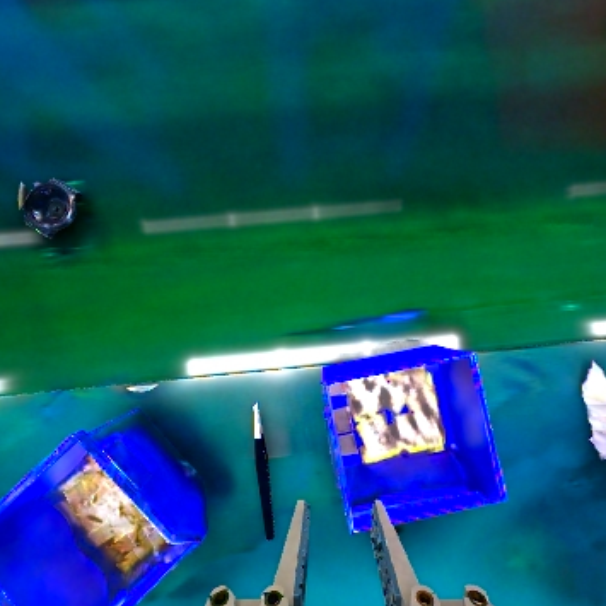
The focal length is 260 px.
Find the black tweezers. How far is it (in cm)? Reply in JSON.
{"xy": [267, 492], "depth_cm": 22.8}
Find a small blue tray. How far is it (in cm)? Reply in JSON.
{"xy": [475, 463], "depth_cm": 20.5}
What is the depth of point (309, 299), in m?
0.244
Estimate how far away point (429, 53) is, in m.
0.259
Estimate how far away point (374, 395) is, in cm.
23.5
